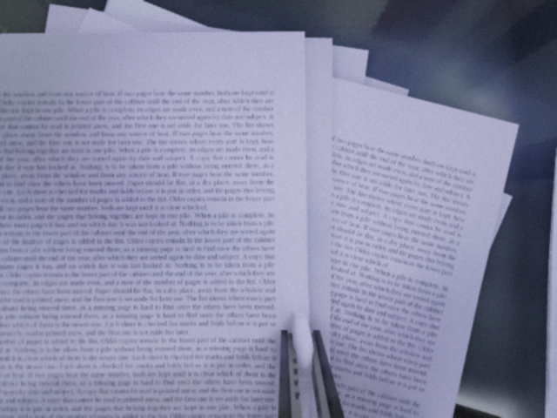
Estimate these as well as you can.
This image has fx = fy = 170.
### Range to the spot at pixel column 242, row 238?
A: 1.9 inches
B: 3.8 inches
B: 3.8 inches

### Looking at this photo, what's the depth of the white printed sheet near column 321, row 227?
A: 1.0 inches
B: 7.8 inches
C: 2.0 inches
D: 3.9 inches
D: 3.9 inches

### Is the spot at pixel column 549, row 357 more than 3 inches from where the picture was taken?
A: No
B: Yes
B: Yes

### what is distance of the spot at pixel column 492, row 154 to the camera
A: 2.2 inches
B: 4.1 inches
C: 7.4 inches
B: 4.1 inches

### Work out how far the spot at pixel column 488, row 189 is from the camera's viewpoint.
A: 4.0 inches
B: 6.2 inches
A: 4.0 inches

